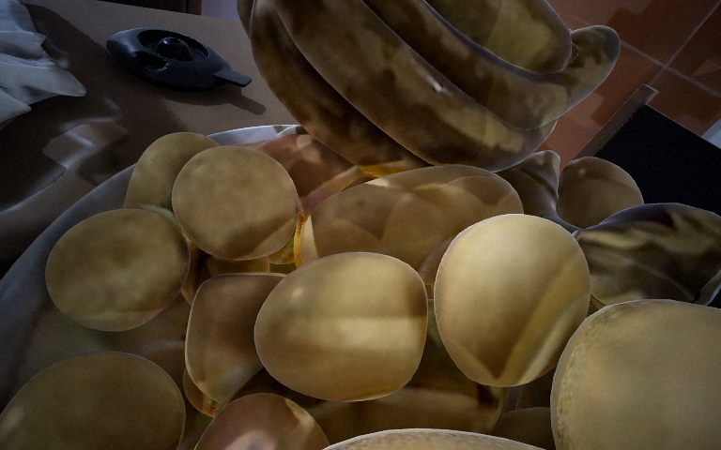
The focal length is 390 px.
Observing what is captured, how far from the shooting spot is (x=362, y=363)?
0.269ft

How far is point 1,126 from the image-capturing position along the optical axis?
0.582ft

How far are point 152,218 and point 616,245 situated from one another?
4.97 inches

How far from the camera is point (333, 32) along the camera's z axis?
11.7 centimetres

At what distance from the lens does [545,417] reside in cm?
9.8

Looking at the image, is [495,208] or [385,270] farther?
[495,208]

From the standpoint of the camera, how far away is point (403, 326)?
8.5 cm

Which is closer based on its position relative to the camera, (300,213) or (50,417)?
(50,417)

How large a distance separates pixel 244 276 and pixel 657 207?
4.63 inches

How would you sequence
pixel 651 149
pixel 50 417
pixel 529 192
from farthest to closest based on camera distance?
1. pixel 651 149
2. pixel 529 192
3. pixel 50 417

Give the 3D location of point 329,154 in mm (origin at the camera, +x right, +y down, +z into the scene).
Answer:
(-12, -29, 157)

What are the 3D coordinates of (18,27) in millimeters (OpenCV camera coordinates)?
(-230, -133, 259)

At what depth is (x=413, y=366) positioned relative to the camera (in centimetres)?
8.9

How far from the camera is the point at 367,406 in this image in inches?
4.12

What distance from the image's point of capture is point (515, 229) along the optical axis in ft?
0.282

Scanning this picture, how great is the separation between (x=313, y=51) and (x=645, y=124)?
1.956ft

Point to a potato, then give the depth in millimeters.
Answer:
(222,198), 115 millimeters

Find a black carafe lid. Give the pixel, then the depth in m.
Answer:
(179, 56), 0.289 m

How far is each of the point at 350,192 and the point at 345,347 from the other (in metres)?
0.063
